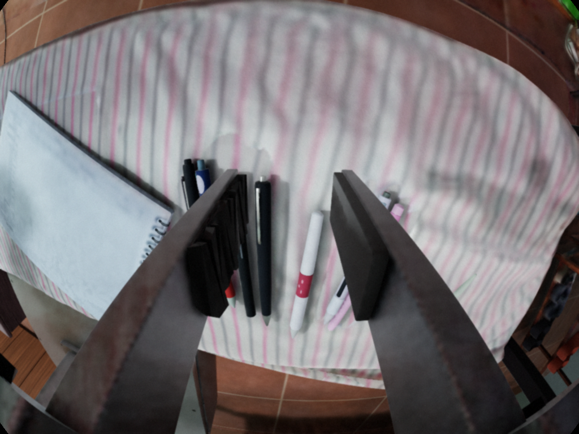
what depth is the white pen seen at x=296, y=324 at ~21.5 centimetres.
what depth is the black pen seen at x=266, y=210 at ~17.5 centimetres.
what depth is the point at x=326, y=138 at ~16.9 centimetres.
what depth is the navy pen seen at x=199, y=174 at ~16.7 centimetres.
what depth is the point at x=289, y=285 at ~21.4 centimetres.
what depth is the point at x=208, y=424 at ~46.5 centimetres.
